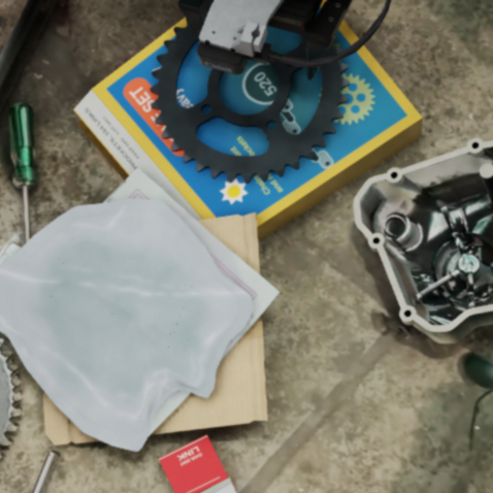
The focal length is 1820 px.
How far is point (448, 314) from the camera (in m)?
1.728
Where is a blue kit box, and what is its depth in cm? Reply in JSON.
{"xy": [130, 120], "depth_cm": 177.3}
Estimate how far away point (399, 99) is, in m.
1.732
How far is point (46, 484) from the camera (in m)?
1.756
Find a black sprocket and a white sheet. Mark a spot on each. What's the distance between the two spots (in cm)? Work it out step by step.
Black sprocket: pixel (184, 125), depth: about 175.6 cm
White sheet: pixel (116, 350), depth: about 172.9 cm
Offset in the image plane: about 22.7 cm
Depth offset = 175.6 - 172.9 = 2.7 cm
Distance = sqrt(offset in the image plane^2 + depth offset^2) = sqrt(22.7^2 + 2.7^2) = 22.9 cm
